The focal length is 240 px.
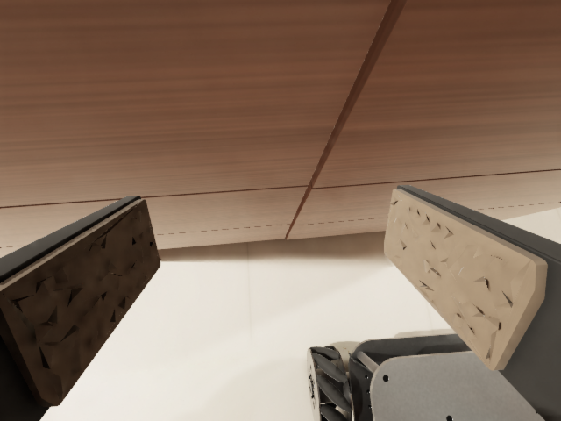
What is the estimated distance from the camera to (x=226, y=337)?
755 mm

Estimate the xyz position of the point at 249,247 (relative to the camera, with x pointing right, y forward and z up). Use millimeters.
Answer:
(-109, 829, -130)

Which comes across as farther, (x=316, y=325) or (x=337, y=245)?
(x=337, y=245)

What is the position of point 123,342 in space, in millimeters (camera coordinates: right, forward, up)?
(-489, 738, -410)

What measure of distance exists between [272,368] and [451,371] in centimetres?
48.0

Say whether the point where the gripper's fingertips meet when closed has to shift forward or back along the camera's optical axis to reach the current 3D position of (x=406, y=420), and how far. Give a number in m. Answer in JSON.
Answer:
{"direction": "forward", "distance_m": 0.385}

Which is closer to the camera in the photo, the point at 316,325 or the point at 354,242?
the point at 316,325

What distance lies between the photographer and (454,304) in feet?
0.18

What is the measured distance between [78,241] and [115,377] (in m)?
0.95

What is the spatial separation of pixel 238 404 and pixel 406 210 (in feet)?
2.88

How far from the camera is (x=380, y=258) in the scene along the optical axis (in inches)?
33.10

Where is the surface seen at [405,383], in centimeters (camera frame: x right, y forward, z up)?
(25.3, 48.2, -35.1)

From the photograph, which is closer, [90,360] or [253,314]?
[90,360]

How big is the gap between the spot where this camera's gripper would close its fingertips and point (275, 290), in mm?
763

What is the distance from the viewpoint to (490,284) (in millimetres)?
45

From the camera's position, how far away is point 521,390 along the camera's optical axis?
0.139ft

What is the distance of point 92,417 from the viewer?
0.69m

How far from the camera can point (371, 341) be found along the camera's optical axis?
0.62m

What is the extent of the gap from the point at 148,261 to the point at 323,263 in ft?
2.61

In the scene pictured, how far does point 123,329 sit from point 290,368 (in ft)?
1.77

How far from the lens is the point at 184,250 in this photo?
32.15 inches

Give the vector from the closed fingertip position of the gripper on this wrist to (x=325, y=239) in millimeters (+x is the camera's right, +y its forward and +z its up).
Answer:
(163, 767, -99)

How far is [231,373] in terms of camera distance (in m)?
0.73

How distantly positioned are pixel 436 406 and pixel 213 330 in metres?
0.60

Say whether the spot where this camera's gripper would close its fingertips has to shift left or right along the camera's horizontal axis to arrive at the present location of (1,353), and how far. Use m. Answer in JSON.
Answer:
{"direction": "left", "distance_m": 0.039}
